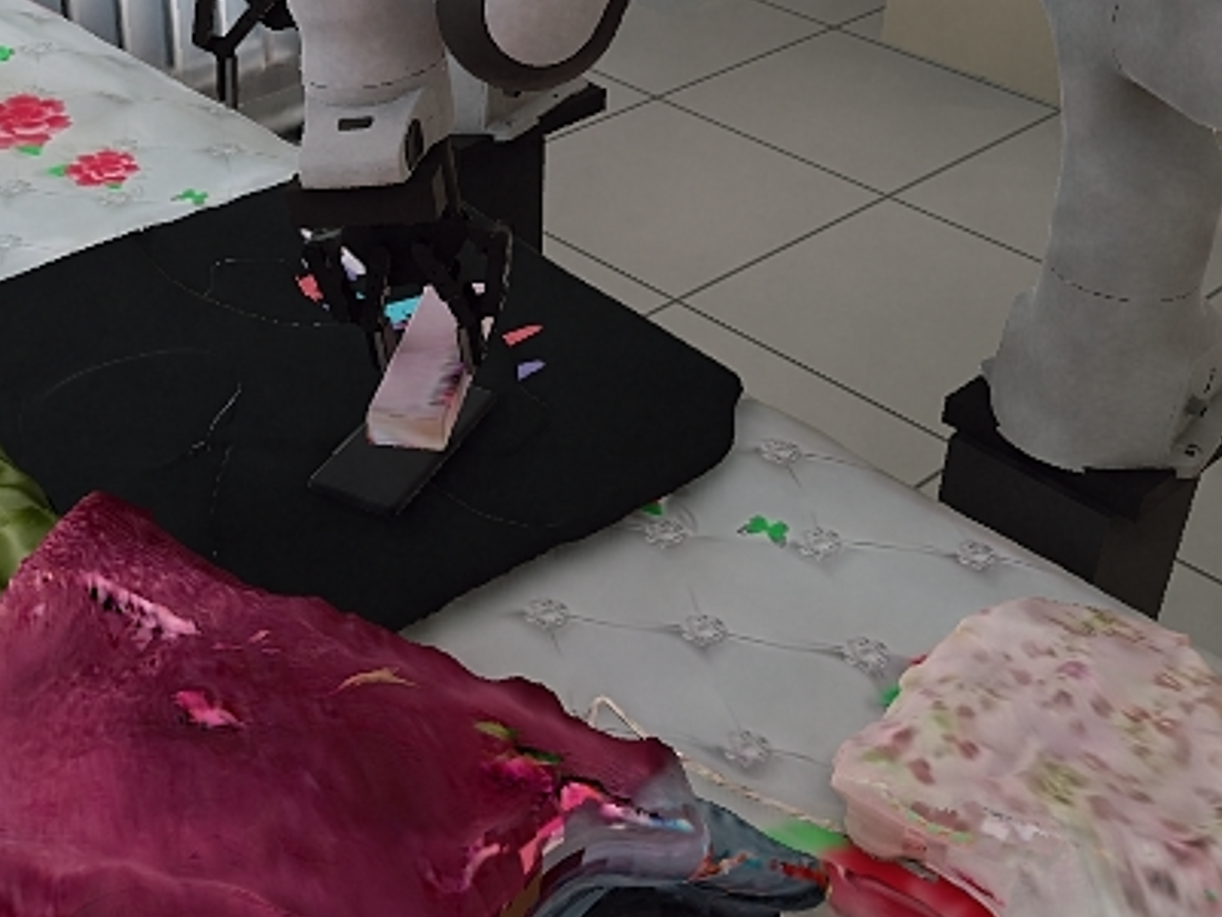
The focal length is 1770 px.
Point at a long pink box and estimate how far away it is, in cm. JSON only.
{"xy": [428, 391], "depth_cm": 112.7}
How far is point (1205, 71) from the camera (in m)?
1.08
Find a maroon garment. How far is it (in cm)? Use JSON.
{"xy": [178, 763], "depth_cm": 69.7}
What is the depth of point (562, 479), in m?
1.30
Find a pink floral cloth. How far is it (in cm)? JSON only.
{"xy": [998, 769], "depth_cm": 100.9}
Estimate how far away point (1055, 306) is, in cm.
127.3
